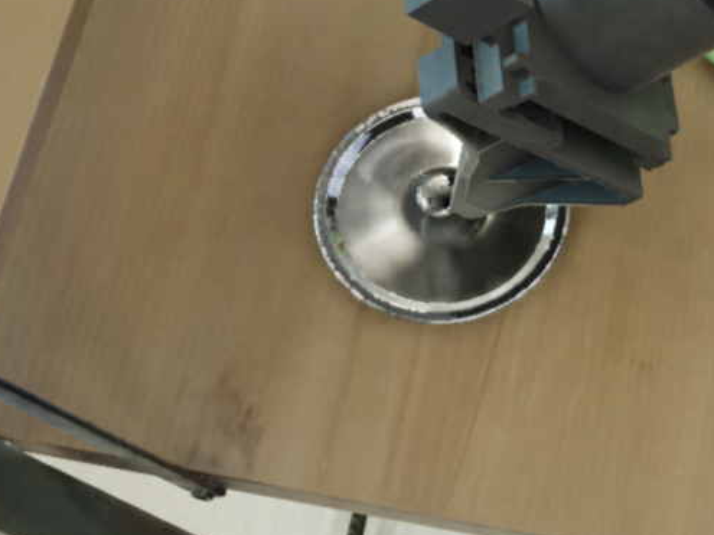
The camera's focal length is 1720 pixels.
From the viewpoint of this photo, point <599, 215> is 26 in away.
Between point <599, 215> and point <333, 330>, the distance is 4 in.
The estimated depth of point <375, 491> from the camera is 24 in.
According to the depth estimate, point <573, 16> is 21 in from the camera.
